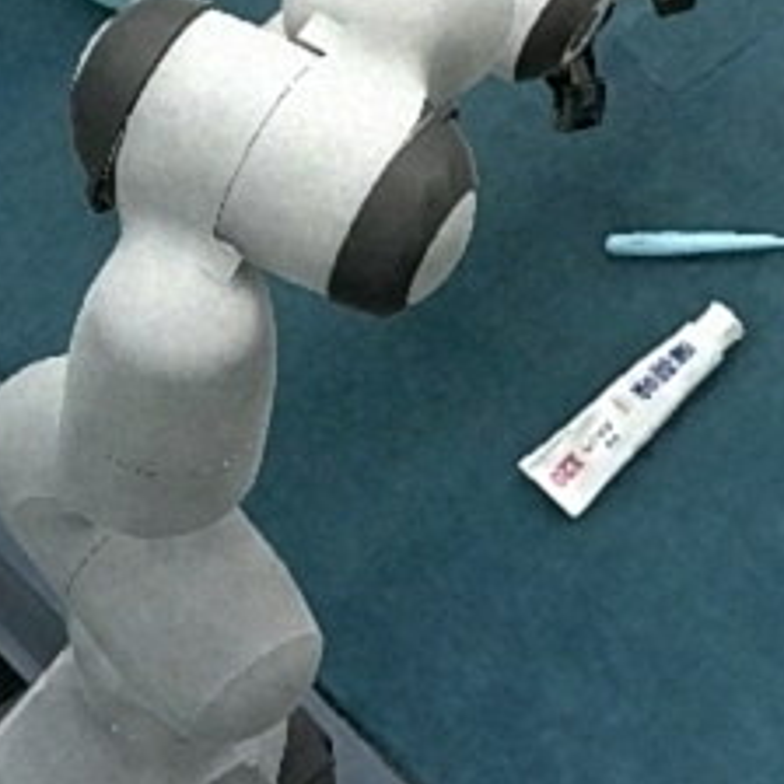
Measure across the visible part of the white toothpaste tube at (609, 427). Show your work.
True size ~ 15.5 cm
Endpoints: (546, 491), (704, 333)
Size in pixels = sqrt((704 - 546)**2 + (491 - 333)**2) = 223 px
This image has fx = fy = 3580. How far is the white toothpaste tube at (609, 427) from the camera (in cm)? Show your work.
Distance = focal length * true size / size in pixels = 3580 * 15.5 / 223 = 248.8 cm
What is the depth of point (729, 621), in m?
2.411
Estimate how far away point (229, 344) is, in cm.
180.7
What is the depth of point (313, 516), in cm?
242.8
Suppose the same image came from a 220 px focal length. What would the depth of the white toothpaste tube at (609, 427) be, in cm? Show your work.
Distance = focal length * true size / size in pixels = 220 * 15.5 / 223 = 15.3 cm
